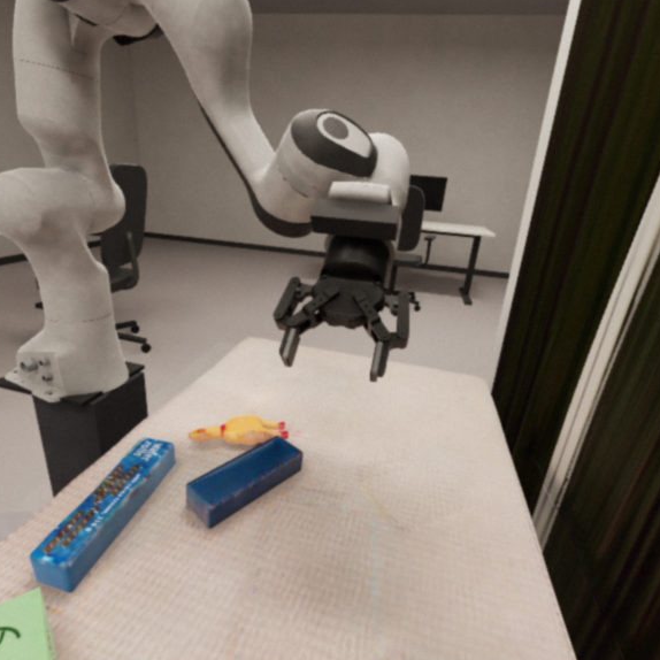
What's the distance to the blue long cookie package @ 110,509 from the camera position in centimeters?
45.1
The point at 577,50 further away than the point at 590,554?
yep
Could you estimate how far the orange rubber chicken @ 246,424 is from the camera in centimeters?
63.1
Depth-wise, how much farther is the point at 47,48 than the point at 60,551 in centimeters?
16.1
